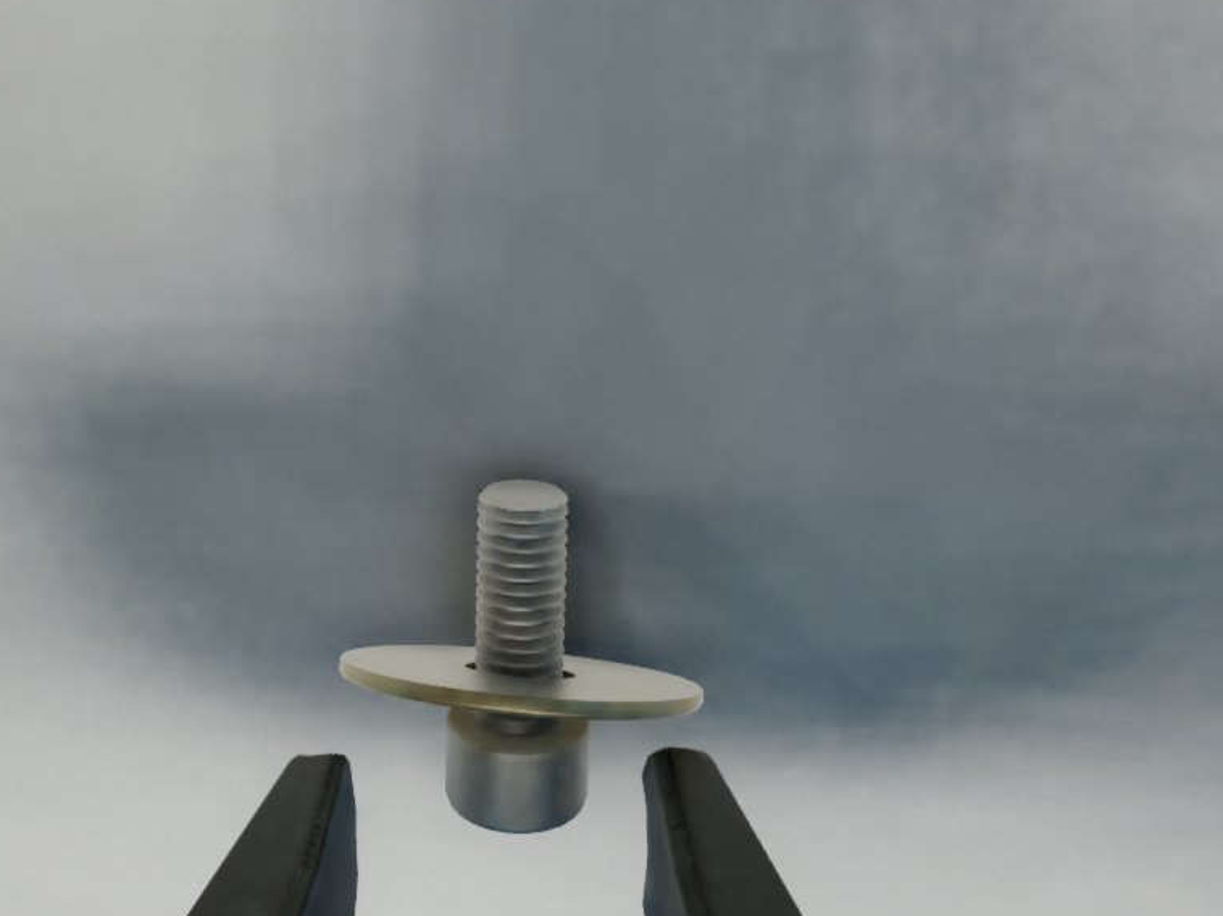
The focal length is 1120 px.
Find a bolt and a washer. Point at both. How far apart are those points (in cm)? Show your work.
Bolt: pixel (512, 587), depth ≈ 9.6 cm
Washer: pixel (368, 666), depth ≈ 9.4 cm
Difference across the image ≈ 1.4 cm
Depth difference = 9.6 − 9.4 = 0.2 cm
Straight-line distance = √(difference across the image² + depth difference²) = √(1.4² + 0.2²) = 1.4 cm
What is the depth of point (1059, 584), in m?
0.105
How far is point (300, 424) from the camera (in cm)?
10.1
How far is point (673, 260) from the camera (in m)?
0.088
